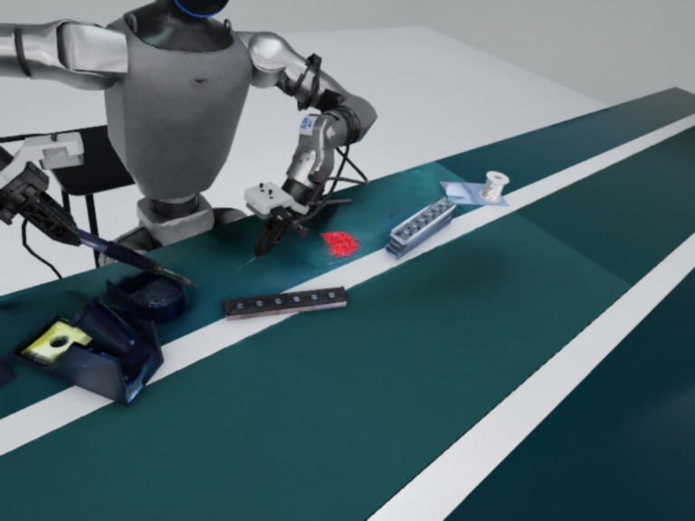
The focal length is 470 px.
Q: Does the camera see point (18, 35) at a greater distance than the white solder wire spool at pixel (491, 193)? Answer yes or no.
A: No.
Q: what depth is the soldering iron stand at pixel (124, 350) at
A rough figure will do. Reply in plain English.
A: 22 inches from the camera.
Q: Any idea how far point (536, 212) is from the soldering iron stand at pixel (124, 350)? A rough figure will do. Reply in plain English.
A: 37 inches or so.
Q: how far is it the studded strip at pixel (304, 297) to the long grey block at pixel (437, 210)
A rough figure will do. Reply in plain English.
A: The distance is about 14 inches.
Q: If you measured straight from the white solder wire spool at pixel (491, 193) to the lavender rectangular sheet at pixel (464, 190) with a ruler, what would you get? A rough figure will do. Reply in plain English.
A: My estimate is 3 inches.
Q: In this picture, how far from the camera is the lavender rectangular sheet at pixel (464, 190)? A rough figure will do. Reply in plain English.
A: 45 inches, roughly.
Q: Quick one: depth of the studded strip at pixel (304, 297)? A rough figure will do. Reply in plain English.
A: The studded strip at pixel (304, 297) sits about 30 inches away.
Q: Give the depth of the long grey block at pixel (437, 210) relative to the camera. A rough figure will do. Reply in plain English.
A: 38 inches.
